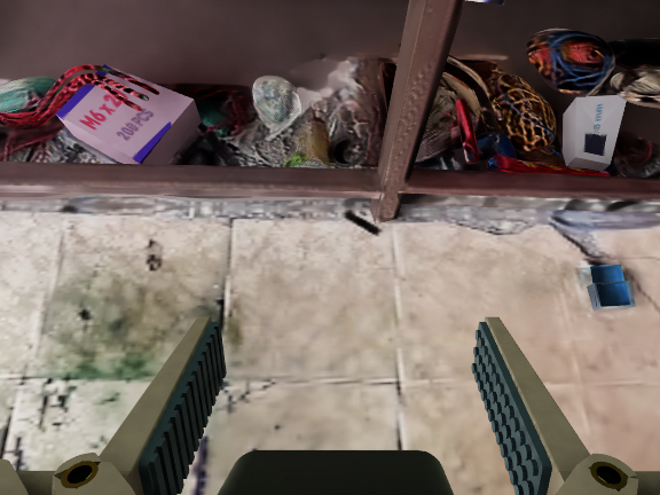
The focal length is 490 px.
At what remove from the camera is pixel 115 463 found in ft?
0.325

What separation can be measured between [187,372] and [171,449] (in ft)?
0.068

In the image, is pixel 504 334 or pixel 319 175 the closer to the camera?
pixel 504 334

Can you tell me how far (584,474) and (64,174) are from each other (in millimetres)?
879

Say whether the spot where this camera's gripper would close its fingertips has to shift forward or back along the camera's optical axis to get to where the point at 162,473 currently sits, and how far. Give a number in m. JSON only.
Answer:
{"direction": "back", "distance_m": 0.059}

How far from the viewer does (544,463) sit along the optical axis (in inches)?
3.77

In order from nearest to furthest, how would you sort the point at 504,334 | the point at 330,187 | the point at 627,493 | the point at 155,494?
the point at 627,493 < the point at 155,494 < the point at 504,334 < the point at 330,187

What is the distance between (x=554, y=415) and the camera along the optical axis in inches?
4.20

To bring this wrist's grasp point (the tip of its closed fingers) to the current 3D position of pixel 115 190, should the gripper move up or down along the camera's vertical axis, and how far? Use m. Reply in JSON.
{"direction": "up", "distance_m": 0.119}

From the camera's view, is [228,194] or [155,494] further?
[228,194]

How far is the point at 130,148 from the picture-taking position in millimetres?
837

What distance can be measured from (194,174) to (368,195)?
0.948ft

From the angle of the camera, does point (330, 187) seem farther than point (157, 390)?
Yes

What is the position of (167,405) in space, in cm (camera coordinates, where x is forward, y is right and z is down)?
(11.5, -3.7, 3.6)

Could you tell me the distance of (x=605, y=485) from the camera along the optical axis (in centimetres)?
8.3

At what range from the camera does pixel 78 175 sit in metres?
0.810

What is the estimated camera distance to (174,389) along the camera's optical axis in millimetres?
120

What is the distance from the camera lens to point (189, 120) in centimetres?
90.6

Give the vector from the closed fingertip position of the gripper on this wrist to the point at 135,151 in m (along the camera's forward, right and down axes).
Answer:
(0.673, -0.330, -0.186)

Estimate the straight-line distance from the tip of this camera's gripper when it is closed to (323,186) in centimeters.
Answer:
66.1

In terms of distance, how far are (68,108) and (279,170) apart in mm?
378

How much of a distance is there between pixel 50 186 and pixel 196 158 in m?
0.239

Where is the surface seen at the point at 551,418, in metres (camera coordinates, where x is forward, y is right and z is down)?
(0.106, 0.049, 0.038)

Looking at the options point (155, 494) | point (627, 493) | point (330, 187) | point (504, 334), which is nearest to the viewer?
point (627, 493)

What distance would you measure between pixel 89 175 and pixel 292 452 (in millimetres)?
858

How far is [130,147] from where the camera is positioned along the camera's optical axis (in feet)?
2.749

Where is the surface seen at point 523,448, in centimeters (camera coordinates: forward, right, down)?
(10.4, 4.2, 4.3)
